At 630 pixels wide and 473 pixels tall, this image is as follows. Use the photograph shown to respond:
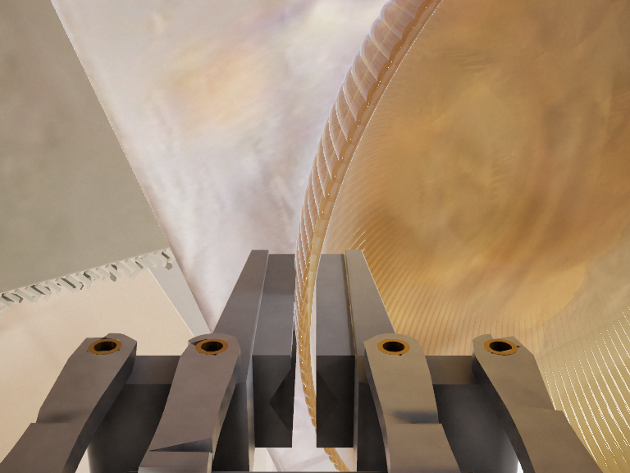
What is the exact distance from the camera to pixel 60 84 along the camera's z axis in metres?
0.55

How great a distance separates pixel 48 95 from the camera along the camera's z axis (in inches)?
21.83

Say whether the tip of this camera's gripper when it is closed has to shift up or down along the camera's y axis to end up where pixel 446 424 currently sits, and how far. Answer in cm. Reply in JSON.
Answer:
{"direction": "down", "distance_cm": 1.8}

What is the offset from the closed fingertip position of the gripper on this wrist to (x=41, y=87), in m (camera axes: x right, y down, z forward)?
(-0.203, -0.127, 0.354)

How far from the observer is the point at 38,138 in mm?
570

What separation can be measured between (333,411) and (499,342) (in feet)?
0.12

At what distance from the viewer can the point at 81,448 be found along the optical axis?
0.11 meters

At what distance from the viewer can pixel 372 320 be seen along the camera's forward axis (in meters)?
0.15

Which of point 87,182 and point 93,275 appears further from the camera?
point 93,275

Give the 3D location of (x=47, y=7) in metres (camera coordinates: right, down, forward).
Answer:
(-0.190, -0.162, 0.521)

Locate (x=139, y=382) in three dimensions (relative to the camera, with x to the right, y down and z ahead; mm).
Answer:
(-31, 26, 129)

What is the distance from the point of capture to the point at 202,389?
0.388ft

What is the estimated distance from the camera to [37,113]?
0.56 meters

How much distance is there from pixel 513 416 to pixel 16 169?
0.54 meters

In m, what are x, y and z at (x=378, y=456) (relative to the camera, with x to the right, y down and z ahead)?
(0.012, 0.040, 0.134)

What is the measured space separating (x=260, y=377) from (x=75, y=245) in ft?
1.74

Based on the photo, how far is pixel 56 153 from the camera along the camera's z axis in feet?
1.91

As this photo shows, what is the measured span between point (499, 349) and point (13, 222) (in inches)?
21.54

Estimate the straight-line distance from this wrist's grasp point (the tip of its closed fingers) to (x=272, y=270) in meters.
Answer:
0.02

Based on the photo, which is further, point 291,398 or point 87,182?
point 87,182

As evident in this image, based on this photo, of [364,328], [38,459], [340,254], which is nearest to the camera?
[38,459]

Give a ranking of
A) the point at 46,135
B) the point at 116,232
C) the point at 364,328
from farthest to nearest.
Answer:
1. the point at 116,232
2. the point at 46,135
3. the point at 364,328

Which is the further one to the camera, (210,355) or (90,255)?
(90,255)

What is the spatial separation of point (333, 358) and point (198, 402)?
35mm

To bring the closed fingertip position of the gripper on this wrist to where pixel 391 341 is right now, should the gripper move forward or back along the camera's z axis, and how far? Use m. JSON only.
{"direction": "back", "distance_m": 0.061}

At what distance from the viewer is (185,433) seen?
4.20 inches

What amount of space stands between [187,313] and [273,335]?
2.473 feet
